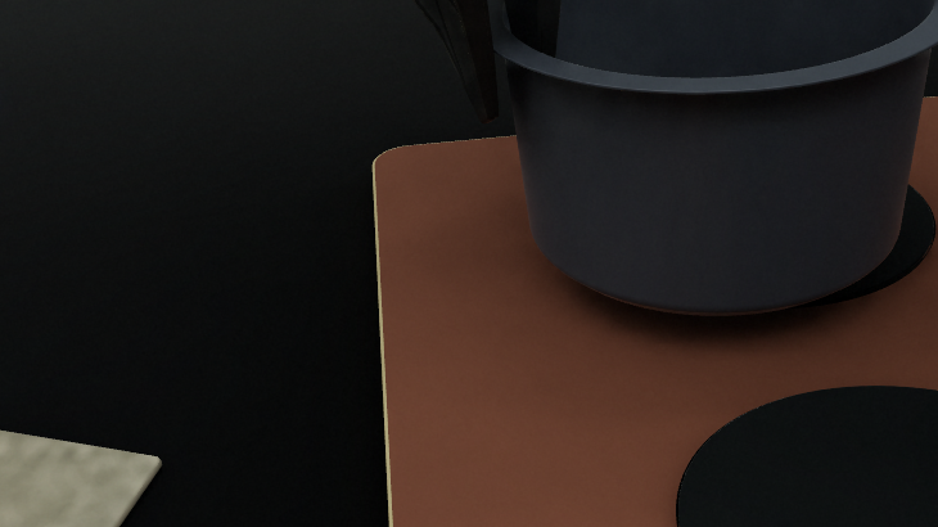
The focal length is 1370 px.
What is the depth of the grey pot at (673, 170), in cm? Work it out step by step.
Real size ≈ 10.2 cm
Opposite edges: (513, 115), (919, 115)
Size in the image = 919 - 513 = 406 px
Distance from the camera = focal length · real size / size in the image = 1370 · 10.2 / 406 = 34.4 cm
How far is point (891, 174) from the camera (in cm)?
35.3
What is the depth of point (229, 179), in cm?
52.6
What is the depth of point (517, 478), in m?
0.336
